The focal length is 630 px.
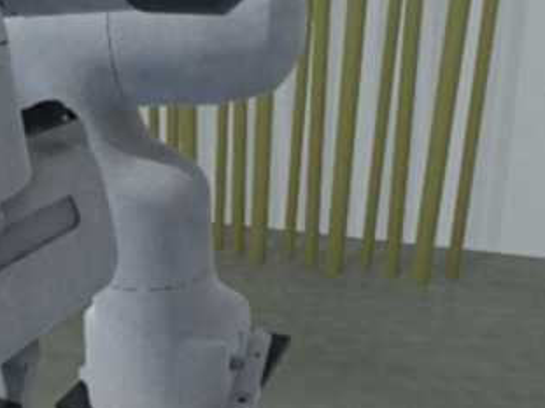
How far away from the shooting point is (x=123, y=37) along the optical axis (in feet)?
1.43

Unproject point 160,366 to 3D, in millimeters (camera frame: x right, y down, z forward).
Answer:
(-97, 139, 517)

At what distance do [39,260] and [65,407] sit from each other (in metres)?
0.37

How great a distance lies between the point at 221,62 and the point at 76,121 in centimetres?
17.4

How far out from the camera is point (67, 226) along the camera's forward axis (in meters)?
0.27

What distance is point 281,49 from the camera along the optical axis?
448mm

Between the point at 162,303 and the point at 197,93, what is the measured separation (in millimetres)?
169

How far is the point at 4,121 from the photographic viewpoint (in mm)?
190

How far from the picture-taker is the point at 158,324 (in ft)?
1.67

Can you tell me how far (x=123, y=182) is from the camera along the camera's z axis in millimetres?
471

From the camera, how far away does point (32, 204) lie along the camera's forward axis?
24.0 cm

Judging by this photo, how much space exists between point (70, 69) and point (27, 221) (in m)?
0.23

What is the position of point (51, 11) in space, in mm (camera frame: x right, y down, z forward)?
(-90, -77, 253)

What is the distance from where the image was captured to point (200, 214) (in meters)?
0.51

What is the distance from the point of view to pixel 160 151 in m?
0.51

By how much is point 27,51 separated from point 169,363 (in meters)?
0.27

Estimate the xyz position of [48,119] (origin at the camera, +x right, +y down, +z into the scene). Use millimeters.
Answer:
(-98, -36, 265)
